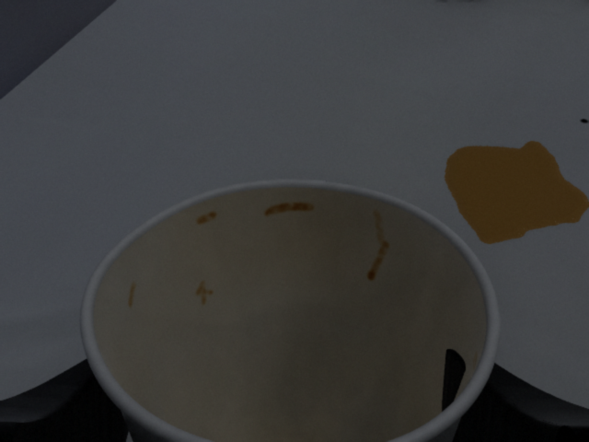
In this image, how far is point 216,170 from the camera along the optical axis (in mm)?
372

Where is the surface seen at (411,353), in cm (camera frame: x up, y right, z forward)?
(-3.5, 3.1, 18.6)

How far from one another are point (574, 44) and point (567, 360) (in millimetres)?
256

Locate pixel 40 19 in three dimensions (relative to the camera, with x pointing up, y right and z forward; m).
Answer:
(0.136, -0.172, 0.481)

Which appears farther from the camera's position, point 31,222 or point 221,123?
point 221,123

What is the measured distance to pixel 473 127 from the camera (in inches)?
15.43

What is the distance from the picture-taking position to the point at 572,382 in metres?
0.27

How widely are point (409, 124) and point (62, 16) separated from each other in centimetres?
26.7

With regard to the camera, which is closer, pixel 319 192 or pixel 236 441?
pixel 319 192

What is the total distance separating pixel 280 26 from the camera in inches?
19.19

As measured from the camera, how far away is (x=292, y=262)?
7.59 inches

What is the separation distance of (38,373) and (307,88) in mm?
230

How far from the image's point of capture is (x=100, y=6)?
543mm

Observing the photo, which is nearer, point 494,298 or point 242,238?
point 494,298

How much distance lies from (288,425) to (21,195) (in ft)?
0.69

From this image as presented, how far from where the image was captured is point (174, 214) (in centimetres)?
17.1

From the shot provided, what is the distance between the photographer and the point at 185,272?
180 mm

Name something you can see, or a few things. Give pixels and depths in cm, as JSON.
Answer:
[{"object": "white paper cup", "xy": [215, 317], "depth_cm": 19.3}]
